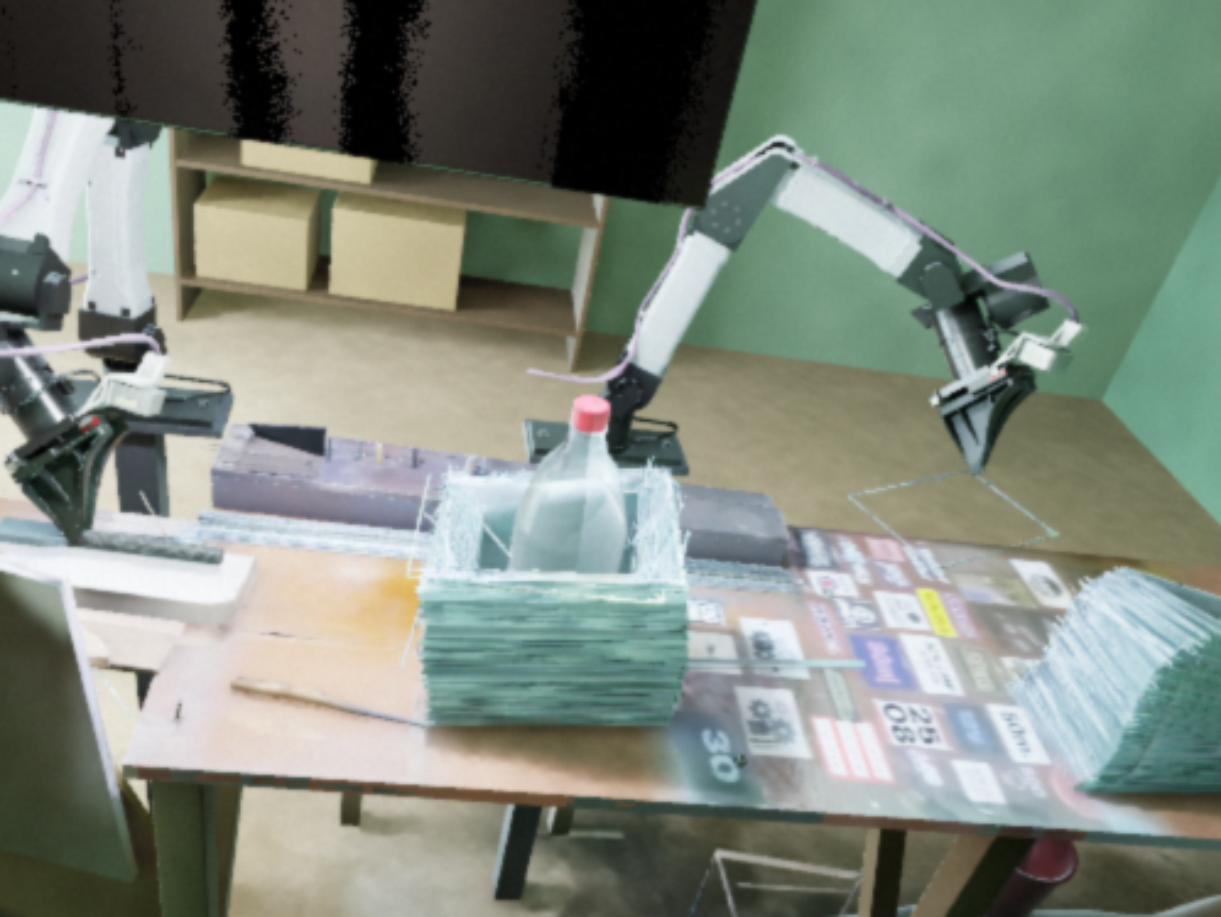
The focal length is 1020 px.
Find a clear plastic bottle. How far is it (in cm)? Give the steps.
Position in the image: (570, 511)
Edge pixels: (525, 494), (625, 507)
Apparent size = sqrt((625 - 525)**2 + (507 - 494)**2) = 101 px
Actual size ~ 8.7 cm
Distance = focal length * actual size / apparent size = 1020 * 8.7 / 101 = 87.9 cm
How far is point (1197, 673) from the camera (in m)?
0.973
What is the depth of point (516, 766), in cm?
94.1
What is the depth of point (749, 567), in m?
1.239
